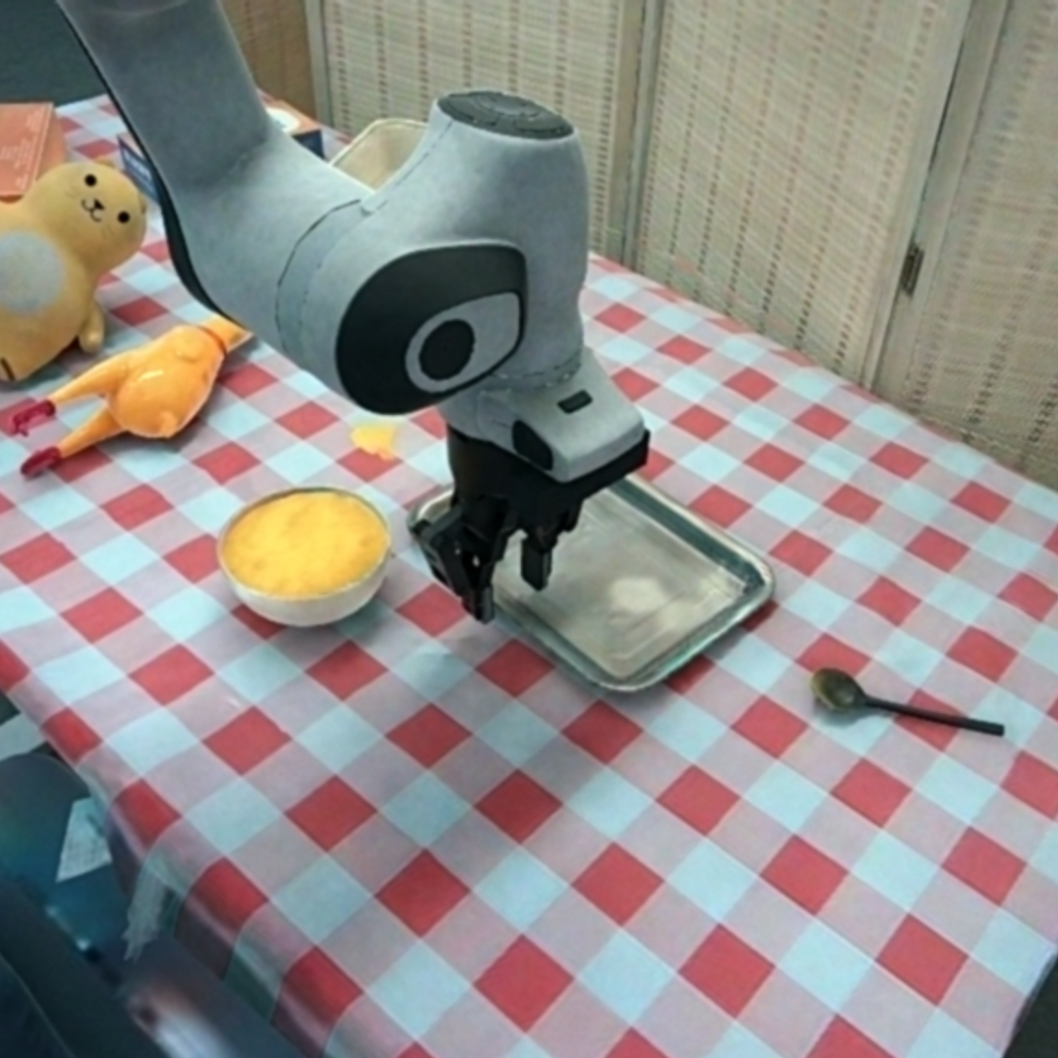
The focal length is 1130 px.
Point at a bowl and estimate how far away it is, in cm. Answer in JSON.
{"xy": [310, 612], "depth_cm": 74.4}
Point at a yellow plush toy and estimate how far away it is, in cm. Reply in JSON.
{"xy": [65, 221], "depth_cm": 92.9}
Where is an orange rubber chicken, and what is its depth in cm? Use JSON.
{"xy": [178, 360], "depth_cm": 90.2}
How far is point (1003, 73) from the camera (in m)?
0.886
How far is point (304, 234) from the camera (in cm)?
52.7
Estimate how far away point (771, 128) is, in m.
1.113
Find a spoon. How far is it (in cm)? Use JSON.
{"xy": [845, 697], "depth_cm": 78.0}
